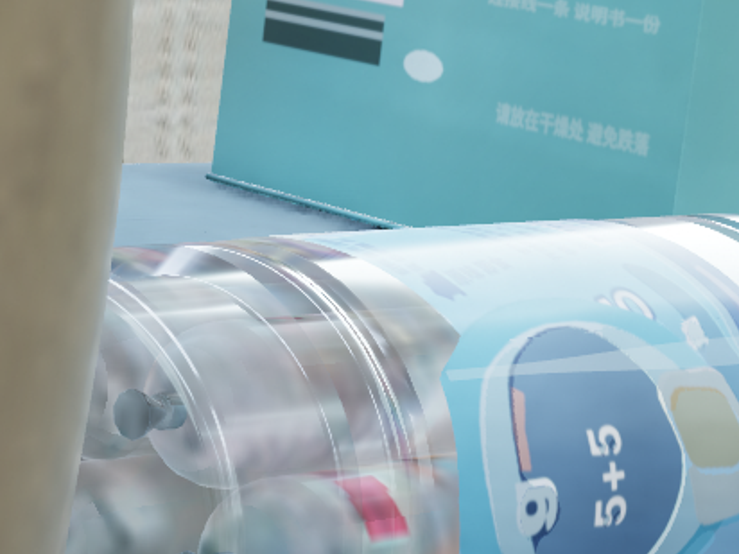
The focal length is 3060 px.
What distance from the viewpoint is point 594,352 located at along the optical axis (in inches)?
12.83

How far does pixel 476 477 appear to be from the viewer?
0.305 m

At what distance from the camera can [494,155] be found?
696 millimetres

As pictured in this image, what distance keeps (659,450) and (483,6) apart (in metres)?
0.377

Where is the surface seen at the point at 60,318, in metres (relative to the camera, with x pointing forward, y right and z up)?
(0.133, -0.013, -0.002)

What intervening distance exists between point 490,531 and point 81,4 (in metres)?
0.183

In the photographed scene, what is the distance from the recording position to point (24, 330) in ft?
0.427

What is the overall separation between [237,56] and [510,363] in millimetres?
460

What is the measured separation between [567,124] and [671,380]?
1.137ft

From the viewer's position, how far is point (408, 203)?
2.358 feet

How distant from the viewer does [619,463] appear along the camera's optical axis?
32.4 centimetres

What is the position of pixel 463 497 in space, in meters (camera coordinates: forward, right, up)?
(0.303, 0.009, -0.022)

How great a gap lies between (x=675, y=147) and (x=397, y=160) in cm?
9.0

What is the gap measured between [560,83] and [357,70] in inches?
2.75

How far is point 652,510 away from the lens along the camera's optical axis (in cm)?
32.9

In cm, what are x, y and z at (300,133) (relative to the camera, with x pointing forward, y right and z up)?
(74.8, -1.7, 3.5)

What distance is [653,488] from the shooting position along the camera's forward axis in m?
0.329

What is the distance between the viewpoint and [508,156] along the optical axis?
692mm
